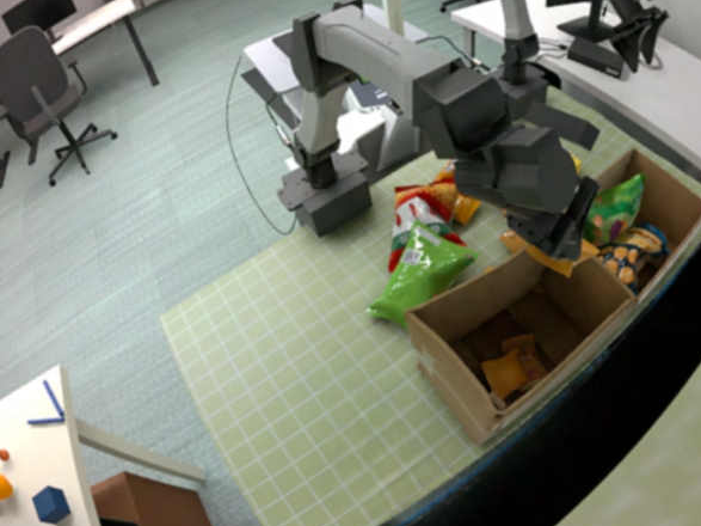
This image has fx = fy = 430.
Query: Now determine: the red snack bag at x=413, y=202 or the black rectangular box at x=612, y=61, which is farther from the camera?
Result: The black rectangular box
Query: i need the depth for the green snack bag at x=422, y=282
Result: 27.9 in
Query: please estimate depth for point x=61, y=434
Result: 27.8 in
Query: Point x=435, y=276 — depth?
Result: 27.9 in
